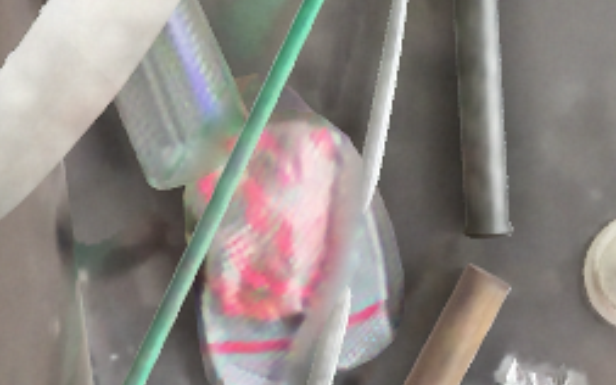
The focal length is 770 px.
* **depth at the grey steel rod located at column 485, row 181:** 16.8 centimetres
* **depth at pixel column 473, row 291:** 16.9 centimetres
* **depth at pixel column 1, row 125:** 11.5 centimetres
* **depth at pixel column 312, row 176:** 17.0 centimetres
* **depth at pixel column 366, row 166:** 17.1 centimetres
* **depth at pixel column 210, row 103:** 16.9 centimetres
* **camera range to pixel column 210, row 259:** 17.4 centimetres
